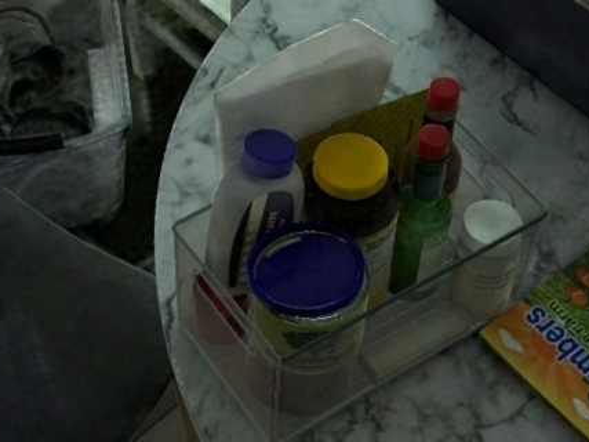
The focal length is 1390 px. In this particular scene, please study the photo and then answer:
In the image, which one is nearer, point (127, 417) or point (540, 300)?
point (540, 300)

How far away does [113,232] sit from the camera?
2131 millimetres

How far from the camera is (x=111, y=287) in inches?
59.36

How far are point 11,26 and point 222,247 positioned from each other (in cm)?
135.5

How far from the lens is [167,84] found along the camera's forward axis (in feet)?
7.67

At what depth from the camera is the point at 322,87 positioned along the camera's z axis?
1023 mm

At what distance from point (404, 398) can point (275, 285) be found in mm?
169

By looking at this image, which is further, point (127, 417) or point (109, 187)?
point (109, 187)

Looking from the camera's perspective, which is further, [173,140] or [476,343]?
[173,140]

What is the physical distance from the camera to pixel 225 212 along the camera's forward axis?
1.01 metres

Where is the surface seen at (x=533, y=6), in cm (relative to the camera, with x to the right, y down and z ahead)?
(21.9, -19.7, 127.2)

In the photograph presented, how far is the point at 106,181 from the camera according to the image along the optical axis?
2.09 metres

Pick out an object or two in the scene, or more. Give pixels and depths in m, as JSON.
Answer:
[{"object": "clear box", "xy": [294, 388], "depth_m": 1.000}, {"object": "blue-lidded container", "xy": [322, 289], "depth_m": 0.988}, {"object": "white package", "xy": [349, 79], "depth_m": 1.034}]

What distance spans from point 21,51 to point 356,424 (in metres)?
1.34

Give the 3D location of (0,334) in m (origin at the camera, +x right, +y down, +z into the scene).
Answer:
(-0.311, 0.120, 1.471)

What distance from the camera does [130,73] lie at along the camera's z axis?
92.59 inches

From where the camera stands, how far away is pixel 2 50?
2.23 m

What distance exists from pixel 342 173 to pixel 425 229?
94 mm
